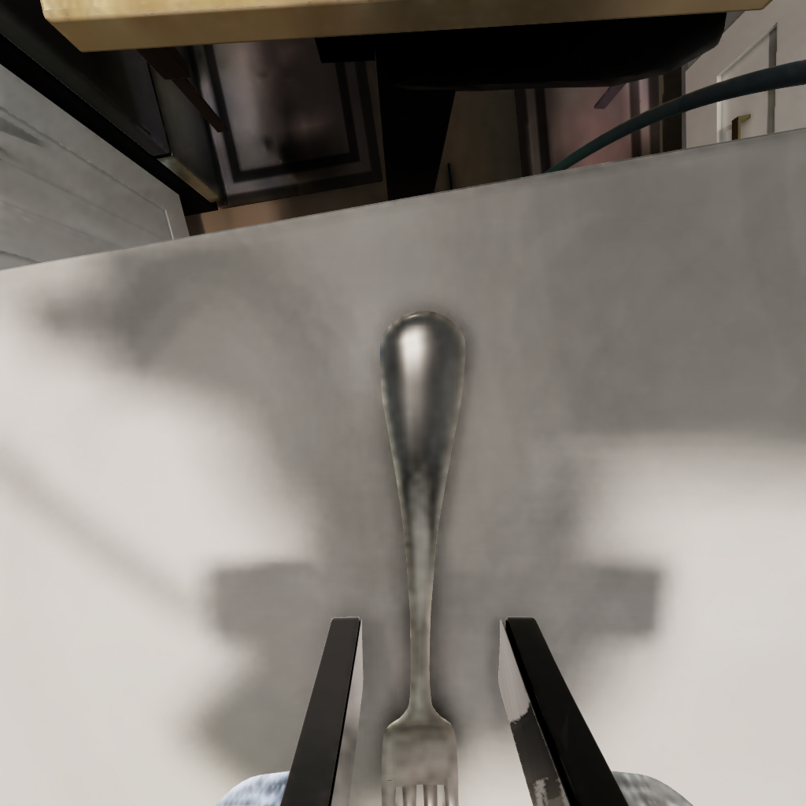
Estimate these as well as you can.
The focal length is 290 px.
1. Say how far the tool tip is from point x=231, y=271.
0.112 m
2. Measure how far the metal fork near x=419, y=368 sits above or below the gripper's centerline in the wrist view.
Up: 0.071 m
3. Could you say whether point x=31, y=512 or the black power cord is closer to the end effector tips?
Point x=31, y=512
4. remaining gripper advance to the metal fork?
0.013 m
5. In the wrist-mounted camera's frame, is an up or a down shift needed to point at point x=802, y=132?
Up
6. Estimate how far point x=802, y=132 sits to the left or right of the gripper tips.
Right: 0.093 m
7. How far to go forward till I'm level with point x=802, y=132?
0.018 m
